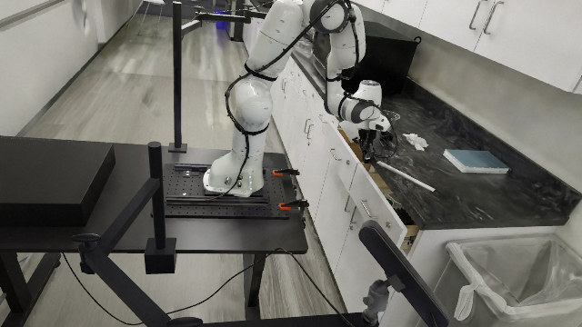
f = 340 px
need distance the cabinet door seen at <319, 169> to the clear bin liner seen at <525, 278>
Approximately 1.14 m
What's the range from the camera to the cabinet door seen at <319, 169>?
Approximately 2.10 m
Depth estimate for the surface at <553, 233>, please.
Approximately 1.32 m
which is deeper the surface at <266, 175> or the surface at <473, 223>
The surface at <266, 175>
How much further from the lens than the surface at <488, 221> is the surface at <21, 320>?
Approximately 0.24 m
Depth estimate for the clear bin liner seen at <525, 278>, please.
Approximately 1.37 m
